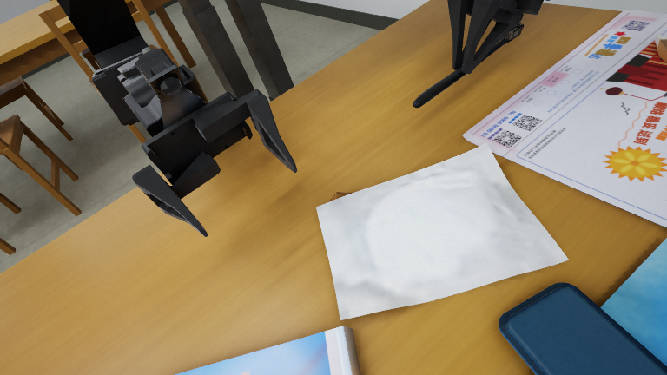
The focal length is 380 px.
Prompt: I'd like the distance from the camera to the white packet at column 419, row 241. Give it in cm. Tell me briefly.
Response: The camera is 34.8 cm from the white packet at column 419, row 241.

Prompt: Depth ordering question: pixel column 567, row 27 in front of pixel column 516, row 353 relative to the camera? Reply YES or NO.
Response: NO

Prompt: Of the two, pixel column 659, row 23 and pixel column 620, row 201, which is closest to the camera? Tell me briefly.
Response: That's pixel column 620, row 201.

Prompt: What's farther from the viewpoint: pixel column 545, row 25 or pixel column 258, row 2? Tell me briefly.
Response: Pixel column 258, row 2 is farther.

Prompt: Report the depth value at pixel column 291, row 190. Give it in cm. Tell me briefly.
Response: About 46.2 cm.

